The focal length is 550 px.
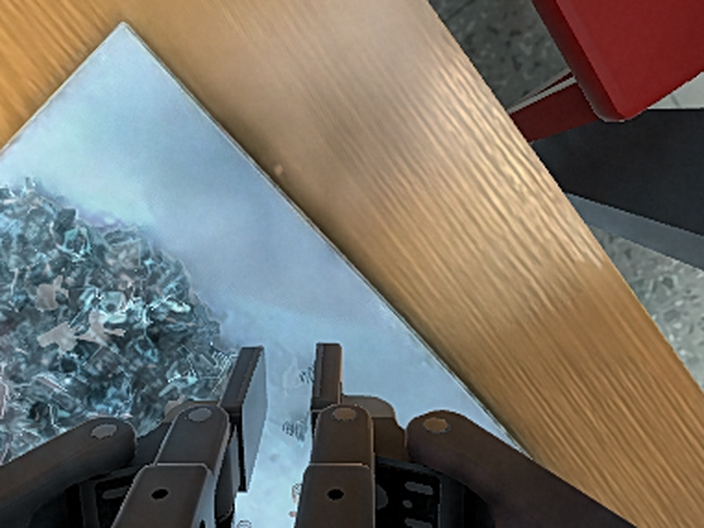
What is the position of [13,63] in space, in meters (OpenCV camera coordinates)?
(-0.120, -0.071, 0.181)

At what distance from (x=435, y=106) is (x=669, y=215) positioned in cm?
43.1

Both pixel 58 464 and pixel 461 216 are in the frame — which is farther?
pixel 461 216

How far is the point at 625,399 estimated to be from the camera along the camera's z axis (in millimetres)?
233

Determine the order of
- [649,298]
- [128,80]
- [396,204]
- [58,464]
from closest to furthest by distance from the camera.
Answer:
[58,464] < [128,80] < [396,204] < [649,298]

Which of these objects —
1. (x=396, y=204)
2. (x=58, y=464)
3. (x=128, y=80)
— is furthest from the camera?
(x=396, y=204)

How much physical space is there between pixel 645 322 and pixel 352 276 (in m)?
0.119

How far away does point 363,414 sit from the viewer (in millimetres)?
118

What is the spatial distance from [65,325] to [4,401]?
29mm

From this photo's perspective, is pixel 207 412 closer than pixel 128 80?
Yes

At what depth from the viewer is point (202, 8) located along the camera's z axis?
0.181 meters

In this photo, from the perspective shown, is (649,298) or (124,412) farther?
(649,298)

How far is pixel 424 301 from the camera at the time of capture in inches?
8.51

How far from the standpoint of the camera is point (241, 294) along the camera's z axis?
202 mm

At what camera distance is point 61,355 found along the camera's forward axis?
175 millimetres

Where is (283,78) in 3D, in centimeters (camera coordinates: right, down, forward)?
(-2.5, -6.7, 18.9)

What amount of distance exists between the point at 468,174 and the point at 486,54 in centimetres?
77.1

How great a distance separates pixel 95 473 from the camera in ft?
0.343

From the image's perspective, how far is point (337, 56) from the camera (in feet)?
0.619

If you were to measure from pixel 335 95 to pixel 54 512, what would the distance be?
148 mm

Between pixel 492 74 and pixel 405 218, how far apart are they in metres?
0.780

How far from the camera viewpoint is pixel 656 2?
45.3 centimetres

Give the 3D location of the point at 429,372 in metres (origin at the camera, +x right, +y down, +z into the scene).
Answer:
(0.029, 0.041, 0.215)
